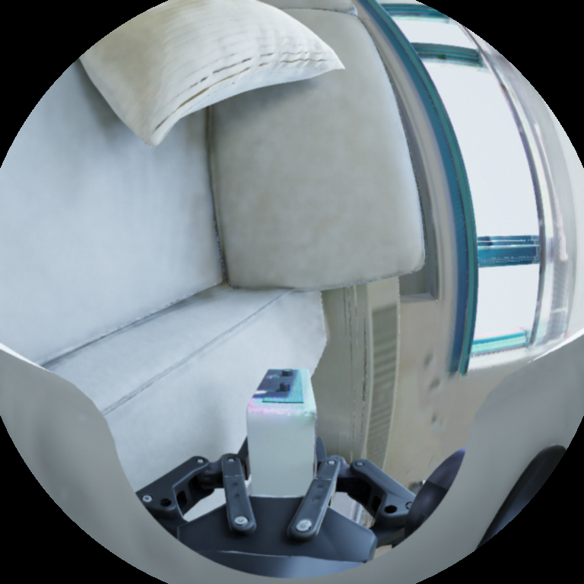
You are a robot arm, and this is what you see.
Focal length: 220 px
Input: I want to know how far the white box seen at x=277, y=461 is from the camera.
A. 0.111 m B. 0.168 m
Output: A
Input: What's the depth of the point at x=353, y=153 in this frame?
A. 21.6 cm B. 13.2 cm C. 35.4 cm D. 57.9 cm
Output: C
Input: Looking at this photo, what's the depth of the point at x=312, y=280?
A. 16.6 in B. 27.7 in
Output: A
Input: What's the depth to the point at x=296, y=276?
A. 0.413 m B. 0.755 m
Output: A
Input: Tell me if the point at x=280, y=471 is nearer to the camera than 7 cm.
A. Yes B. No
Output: B
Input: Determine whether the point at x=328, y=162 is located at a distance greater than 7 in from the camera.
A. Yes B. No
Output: A
